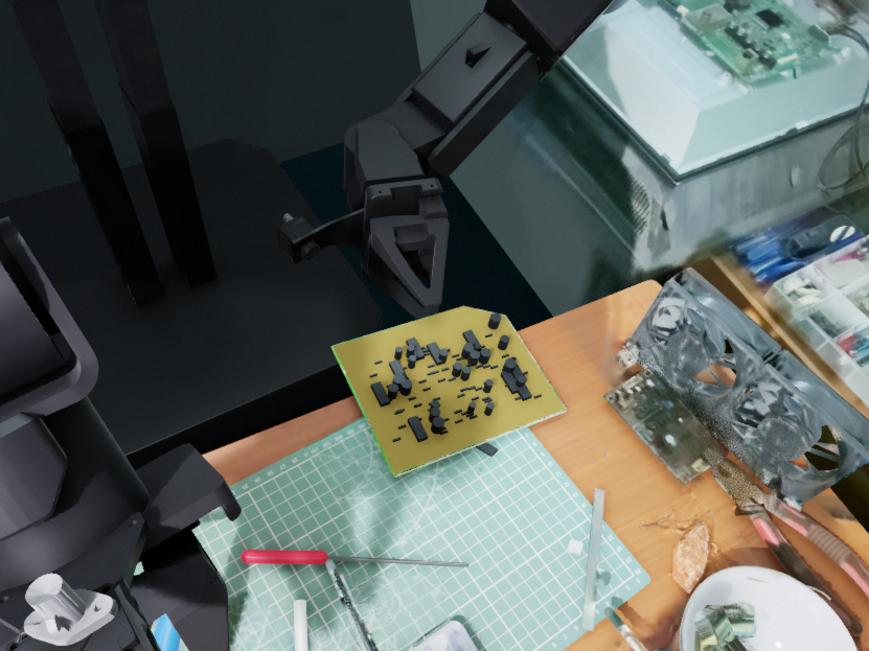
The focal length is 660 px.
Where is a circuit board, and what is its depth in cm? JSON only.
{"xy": [429, 387], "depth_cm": 52.0}
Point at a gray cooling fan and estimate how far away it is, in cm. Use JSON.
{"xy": [761, 434], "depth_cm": 49.5}
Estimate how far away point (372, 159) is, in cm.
58.3
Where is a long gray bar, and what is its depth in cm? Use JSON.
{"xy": [594, 548], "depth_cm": 47.2}
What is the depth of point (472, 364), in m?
0.536
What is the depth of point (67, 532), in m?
0.202
